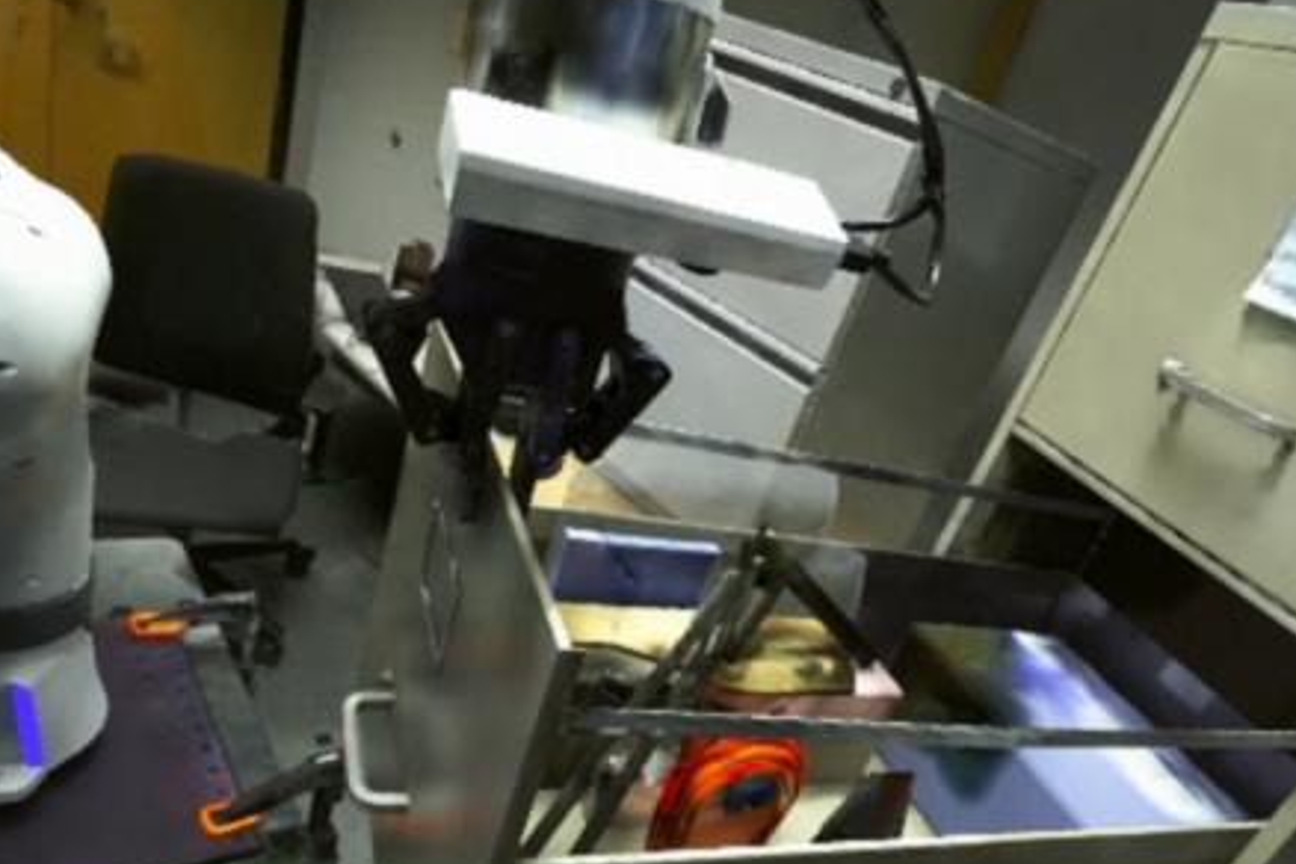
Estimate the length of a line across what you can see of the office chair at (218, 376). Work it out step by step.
Actual size ≈ 51.0 cm
Endpoints: (112, 368), (345, 387)
Apparent size = sqrt((345 - 112)^2 + (387 - 368)^2) = 234 px
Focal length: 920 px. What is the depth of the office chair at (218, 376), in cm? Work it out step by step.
Depth = focal length * actual size / apparent size = 920 * 51.0 / 234 = 200.5 cm
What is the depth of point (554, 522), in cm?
68.2
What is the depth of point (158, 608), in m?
0.92
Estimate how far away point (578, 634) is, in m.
0.65
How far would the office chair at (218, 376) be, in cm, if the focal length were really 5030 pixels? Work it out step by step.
Depth = focal length * actual size / apparent size = 5030 * 51.0 / 234 = 1096.3 cm
